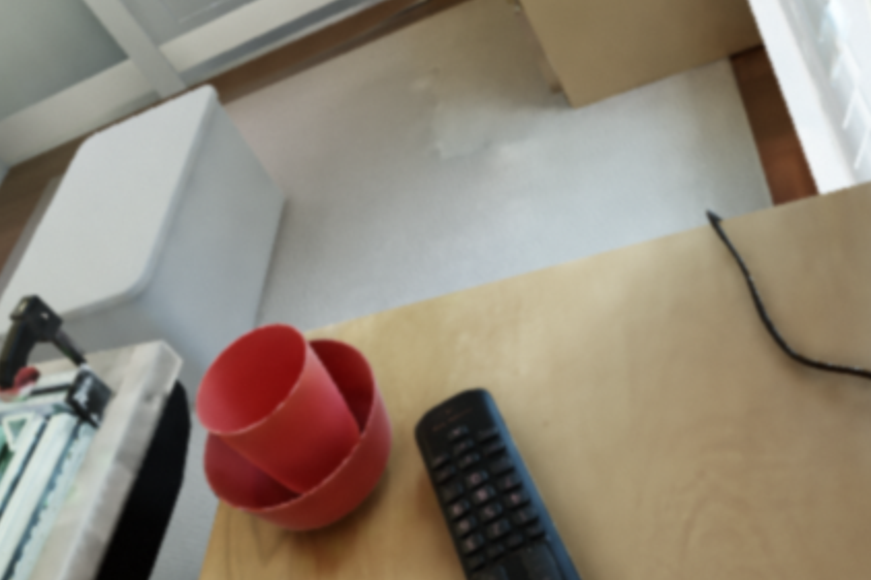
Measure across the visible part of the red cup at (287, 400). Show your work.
True span ≈ 6.8 cm
Edge pixels: (237, 451), (323, 365)
Apparent span = √((323 - 237)² + (451 - 365)²) = 122 px
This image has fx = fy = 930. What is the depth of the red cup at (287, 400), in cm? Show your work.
Depth = focal length × true span / apparent span = 930 × 6.8 / 122 = 51.8 cm
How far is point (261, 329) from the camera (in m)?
0.558
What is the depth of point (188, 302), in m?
1.819
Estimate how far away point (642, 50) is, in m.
1.835
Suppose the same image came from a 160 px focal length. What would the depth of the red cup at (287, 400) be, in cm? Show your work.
Depth = focal length × true span / apparent span = 160 × 6.8 / 122 = 8.9 cm
